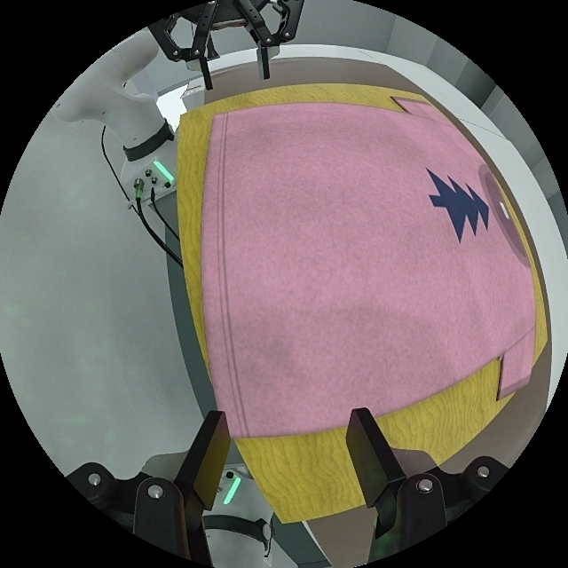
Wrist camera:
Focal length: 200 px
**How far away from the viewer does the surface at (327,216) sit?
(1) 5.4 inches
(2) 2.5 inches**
1

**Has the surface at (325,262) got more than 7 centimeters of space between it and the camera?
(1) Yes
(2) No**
1

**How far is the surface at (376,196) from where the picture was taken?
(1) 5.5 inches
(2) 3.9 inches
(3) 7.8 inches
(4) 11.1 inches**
1

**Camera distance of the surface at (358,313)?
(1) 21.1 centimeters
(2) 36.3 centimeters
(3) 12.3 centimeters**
3

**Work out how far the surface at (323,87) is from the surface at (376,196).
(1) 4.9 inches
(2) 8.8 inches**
2

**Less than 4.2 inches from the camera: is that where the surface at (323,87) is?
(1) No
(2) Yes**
1

